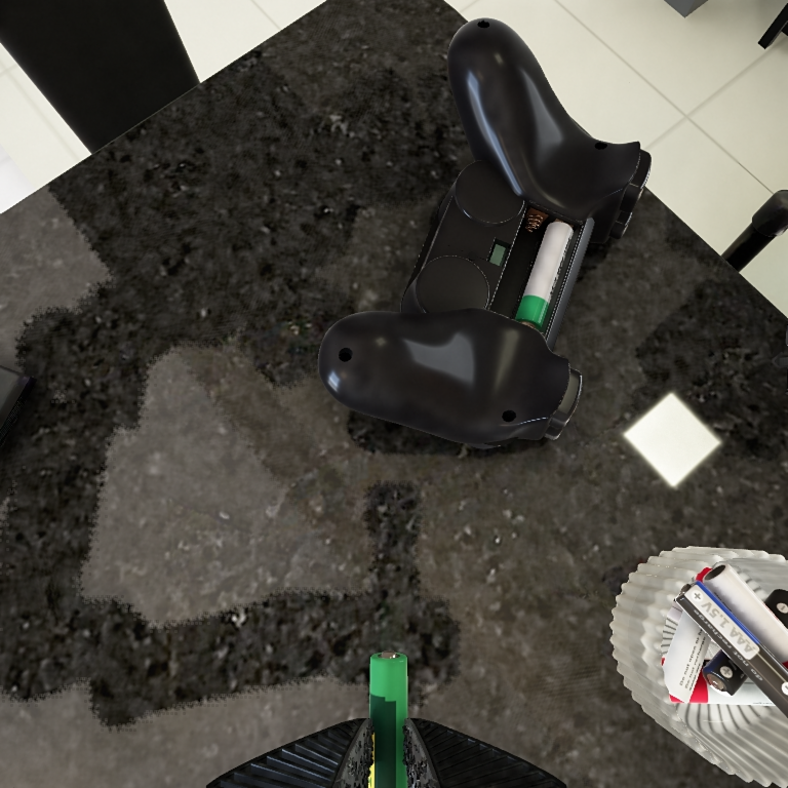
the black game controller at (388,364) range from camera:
171mm.
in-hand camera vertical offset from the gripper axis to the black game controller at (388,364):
Up by 105mm.
